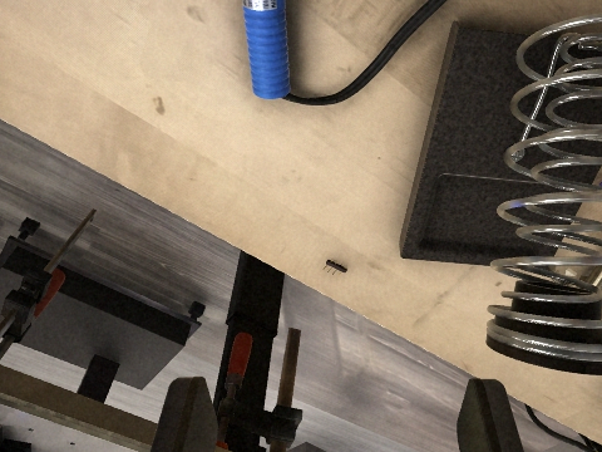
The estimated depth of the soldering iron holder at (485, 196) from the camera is 24.4 centimetres.
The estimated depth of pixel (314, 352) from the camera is 190.2 centimetres.
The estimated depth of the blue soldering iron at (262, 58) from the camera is 20.2 centimetres.
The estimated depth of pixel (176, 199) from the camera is 27.5 centimetres.
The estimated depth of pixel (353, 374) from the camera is 198.2 centimetres.
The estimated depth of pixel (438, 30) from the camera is 20.5 centimetres.
